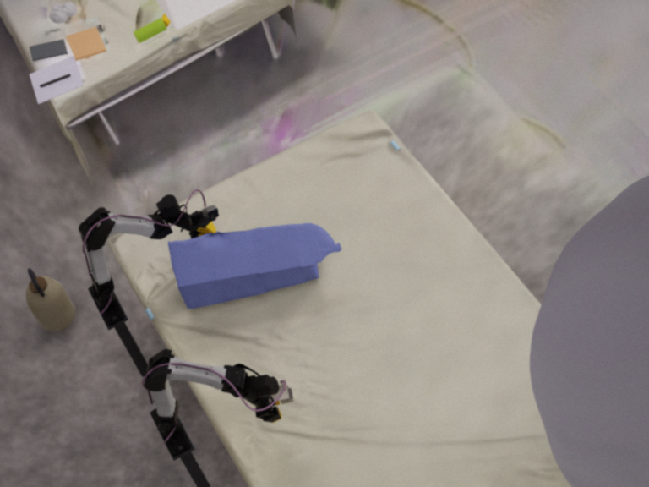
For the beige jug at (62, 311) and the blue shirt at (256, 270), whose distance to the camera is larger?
The beige jug
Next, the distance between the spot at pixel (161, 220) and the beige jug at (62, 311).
About 3.0 feet
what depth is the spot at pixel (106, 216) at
About 14.6 feet
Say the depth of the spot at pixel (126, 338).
About 16.0 feet
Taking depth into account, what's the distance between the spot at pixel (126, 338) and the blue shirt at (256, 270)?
About 2.3 feet
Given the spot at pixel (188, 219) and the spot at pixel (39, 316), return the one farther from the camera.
The spot at pixel (39, 316)
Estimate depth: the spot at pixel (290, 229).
About 14.7 feet
